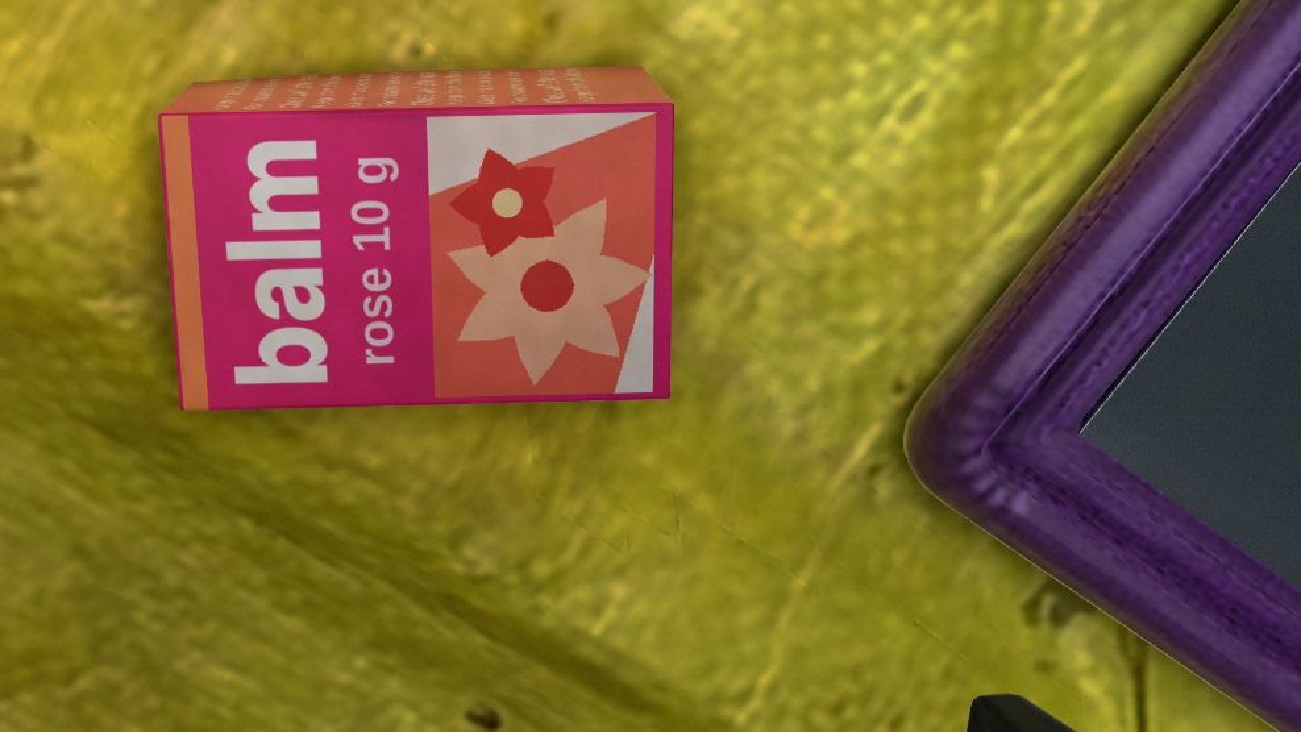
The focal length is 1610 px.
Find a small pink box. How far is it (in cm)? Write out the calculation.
Pixel: (373, 273)
Opposite edges: (167, 244), (672, 231)
Size in the image = sqrt((672 - 167)**2 + (244 - 231)**2) = 505 px
Real size ~ 5.3 cm
Depth = focal length * real size / size in the image = 1610 * 5.3 / 505 = 16.9 cm
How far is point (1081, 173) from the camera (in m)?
0.202
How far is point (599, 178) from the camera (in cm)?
16.8
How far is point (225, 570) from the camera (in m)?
0.211
